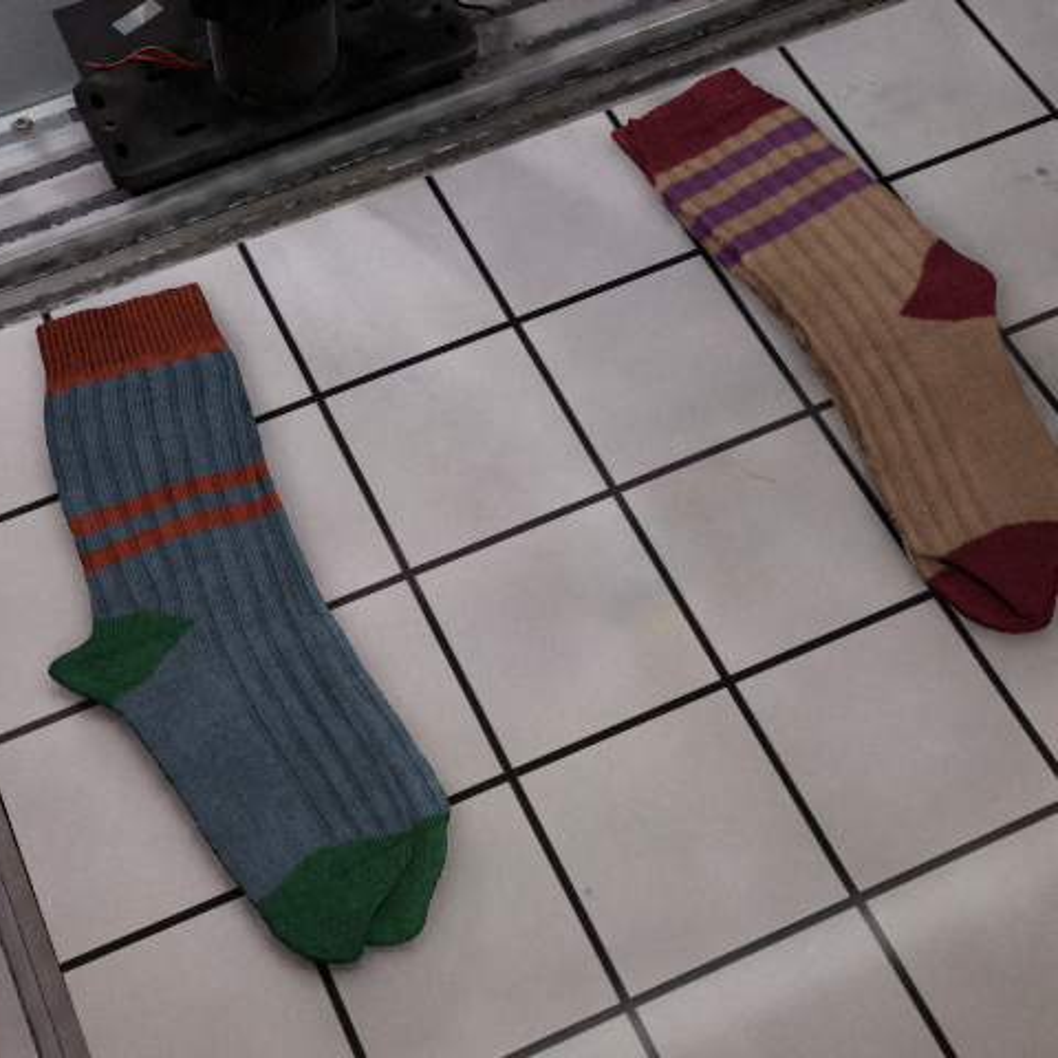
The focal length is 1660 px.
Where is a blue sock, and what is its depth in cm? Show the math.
Pixel: (316, 805)
Edges: (70, 691), (297, 603)
Apparent size = √((297 - 70)² + (691 - 603)²) = 243 px
Physical size ≈ 10.0 cm
Distance = focal length × physical size / apparent size = 1660 × 10.0 / 243 = 68.3 cm
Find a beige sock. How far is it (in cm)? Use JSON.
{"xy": [735, 261], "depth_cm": 78.3}
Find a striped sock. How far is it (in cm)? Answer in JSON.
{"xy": [979, 455], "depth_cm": 72.3}
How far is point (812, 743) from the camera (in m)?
0.673
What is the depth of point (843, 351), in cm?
75.0
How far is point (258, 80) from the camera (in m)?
0.805
